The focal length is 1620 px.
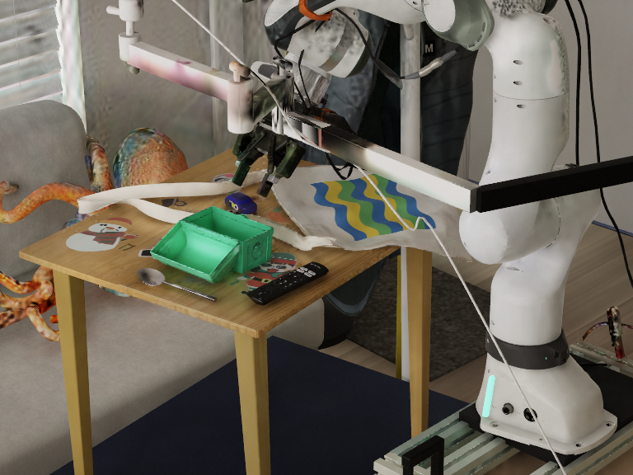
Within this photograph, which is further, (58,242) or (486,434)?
(58,242)

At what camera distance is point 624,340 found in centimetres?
437.9

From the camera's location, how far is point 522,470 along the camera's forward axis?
2.472 m

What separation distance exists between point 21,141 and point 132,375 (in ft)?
2.240

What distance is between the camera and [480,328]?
4.426 m

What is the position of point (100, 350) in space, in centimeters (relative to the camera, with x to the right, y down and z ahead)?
(-45.8, 24.1, 345.7)

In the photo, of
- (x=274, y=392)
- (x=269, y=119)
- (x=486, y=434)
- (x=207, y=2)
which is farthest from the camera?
(x=207, y=2)

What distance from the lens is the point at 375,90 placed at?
3.334 meters

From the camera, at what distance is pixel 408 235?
2.727m

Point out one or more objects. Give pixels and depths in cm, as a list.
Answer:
- silver spoon [150, 277]: 259.0 cm
- green box [213, 241]: 262.0 cm
- toy car [232, 199]: 284.0 cm

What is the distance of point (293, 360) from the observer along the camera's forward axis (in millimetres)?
3430

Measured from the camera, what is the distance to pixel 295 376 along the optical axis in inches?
132.64

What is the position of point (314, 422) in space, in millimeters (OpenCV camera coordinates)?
(-4, 365, 3200)

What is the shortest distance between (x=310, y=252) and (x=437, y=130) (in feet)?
2.068

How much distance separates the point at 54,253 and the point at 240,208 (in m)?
0.337

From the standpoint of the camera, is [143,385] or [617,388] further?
[143,385]

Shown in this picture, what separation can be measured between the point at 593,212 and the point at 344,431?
92.8 cm

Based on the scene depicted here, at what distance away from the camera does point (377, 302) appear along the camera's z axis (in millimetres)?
4571
